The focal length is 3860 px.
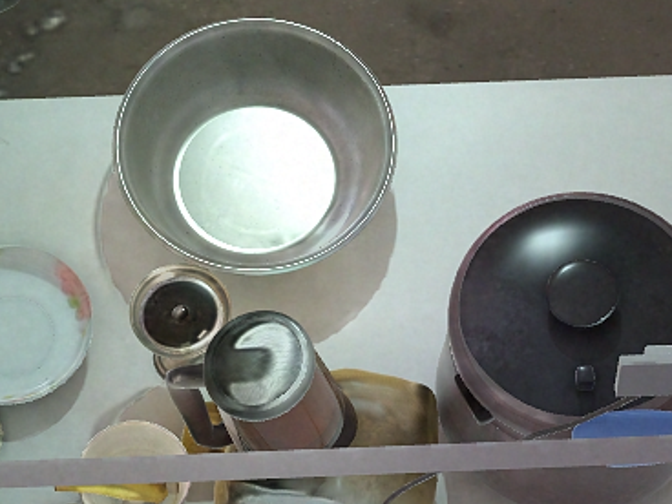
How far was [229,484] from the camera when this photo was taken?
4.29 meters

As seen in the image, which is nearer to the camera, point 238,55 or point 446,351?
point 446,351

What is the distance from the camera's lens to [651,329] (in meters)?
4.15

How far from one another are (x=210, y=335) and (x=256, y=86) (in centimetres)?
38.8

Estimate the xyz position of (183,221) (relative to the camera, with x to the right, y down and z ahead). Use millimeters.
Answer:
(-179, -35, 4525)

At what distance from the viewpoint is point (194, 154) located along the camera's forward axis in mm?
4561

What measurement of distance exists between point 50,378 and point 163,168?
29.7 centimetres

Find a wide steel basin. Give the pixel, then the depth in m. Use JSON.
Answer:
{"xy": [291, 134], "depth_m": 4.570}

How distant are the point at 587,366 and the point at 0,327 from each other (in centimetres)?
75.0

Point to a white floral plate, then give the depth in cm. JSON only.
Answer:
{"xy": [2, 305], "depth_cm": 448.4}

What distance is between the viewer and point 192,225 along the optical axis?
4524mm

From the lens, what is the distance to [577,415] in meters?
4.13

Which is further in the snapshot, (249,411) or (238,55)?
(238,55)

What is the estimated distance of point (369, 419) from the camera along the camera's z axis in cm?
430.1

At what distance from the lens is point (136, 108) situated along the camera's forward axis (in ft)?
14.73

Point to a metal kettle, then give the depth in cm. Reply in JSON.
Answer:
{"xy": [304, 411], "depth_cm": 414.1}

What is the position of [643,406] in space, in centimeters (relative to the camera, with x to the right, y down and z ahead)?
(32.8, 16.5, 413.0)

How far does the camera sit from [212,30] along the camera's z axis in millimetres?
4519

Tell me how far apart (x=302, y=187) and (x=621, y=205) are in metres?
0.48
